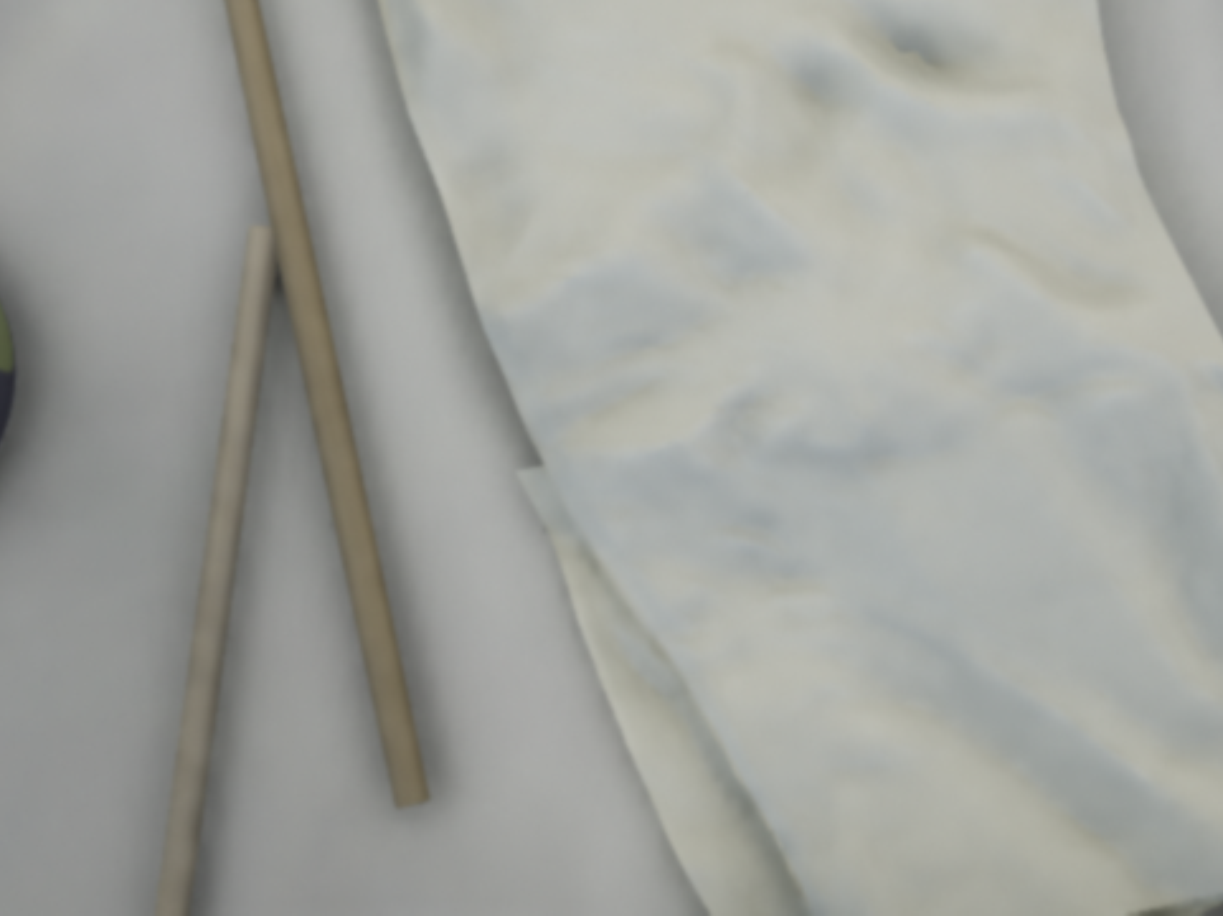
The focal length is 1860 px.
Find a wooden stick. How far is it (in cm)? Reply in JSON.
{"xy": [247, 29], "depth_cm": 28.3}
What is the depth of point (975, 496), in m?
0.251
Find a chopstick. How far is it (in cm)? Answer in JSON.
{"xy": [176, 828], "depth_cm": 26.5}
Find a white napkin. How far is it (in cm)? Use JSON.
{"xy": [803, 356], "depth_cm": 25.3}
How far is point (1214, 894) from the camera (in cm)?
24.7
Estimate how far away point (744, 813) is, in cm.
26.4
